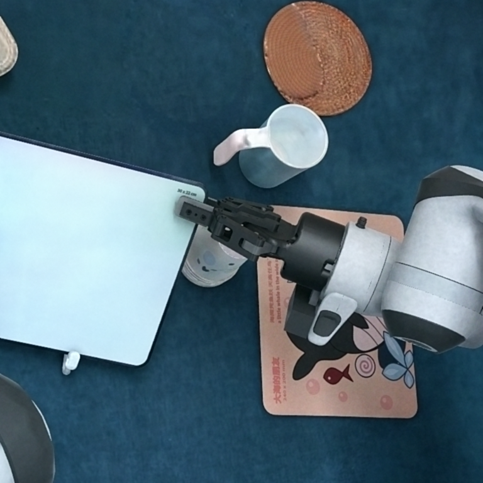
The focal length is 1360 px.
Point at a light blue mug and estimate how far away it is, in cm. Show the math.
Location: (285, 145)
Opposite edges: (240, 167), (322, 122)
Size in pixels = √((322 - 240)² + (167 - 122)²) = 94 px
Actual size ≈ 11.6 cm
Distance from the camera = focal length × actual size / size in pixels = 1360 × 11.6 / 94 = 167.8 cm
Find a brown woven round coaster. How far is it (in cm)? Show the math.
Location: (317, 56)
Opposite edges: (290, 4), (344, 111)
Size in pixels = √((344 - 290)² + (111 - 4)²) = 120 px
Actual size ≈ 15.3 cm
Distance from the camera = focal length × actual size / size in pixels = 1360 × 15.3 / 120 = 173.4 cm
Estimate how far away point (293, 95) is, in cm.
168.7
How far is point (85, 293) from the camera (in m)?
1.44
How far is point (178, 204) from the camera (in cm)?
141.8
